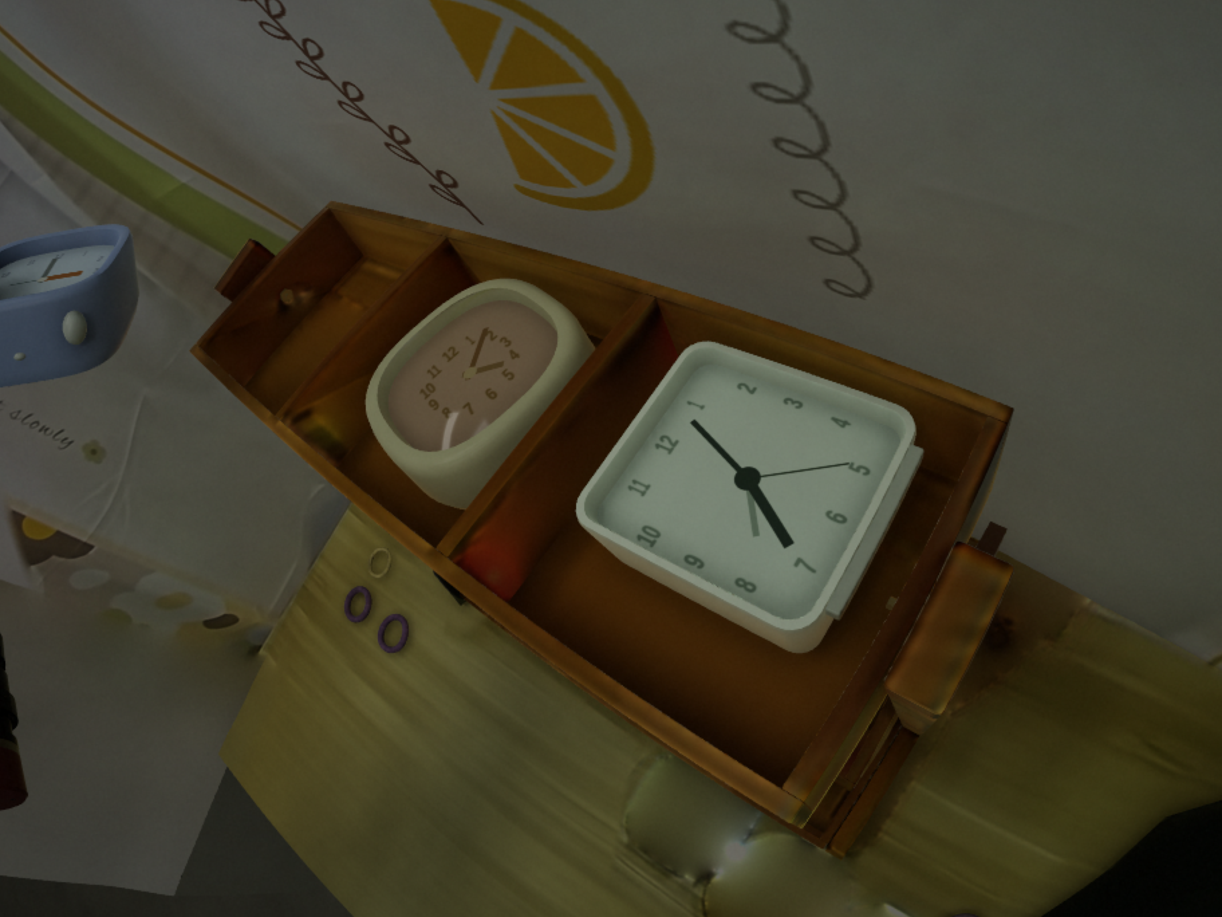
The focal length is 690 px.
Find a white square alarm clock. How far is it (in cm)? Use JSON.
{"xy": [741, 432], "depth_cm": 22.3}
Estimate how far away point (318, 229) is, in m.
0.389
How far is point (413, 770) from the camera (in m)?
0.629
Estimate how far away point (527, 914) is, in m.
0.521
